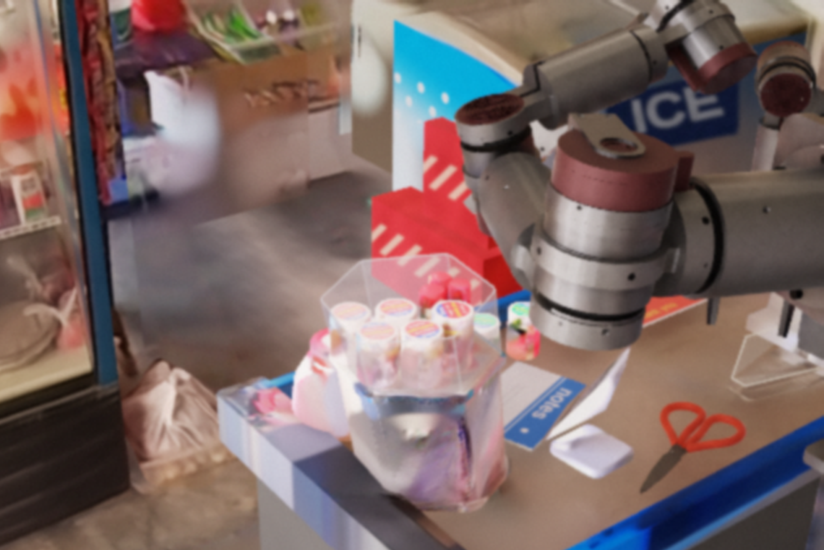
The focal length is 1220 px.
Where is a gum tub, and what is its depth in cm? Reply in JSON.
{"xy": [429, 330], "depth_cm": 144.9}
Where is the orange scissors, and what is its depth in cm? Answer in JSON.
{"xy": [675, 453], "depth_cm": 164.4}
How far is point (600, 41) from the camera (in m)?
1.244
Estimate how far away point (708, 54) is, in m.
1.249
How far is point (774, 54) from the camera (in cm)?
152.9
